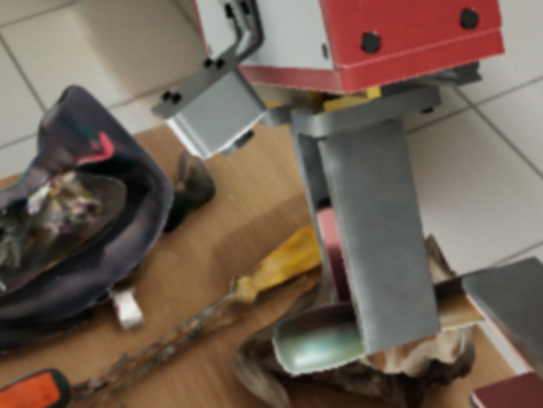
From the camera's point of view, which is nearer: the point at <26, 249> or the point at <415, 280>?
The point at <415, 280>.
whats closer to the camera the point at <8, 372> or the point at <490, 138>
The point at <8, 372>.
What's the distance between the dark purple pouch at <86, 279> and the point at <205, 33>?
48.3 cm.
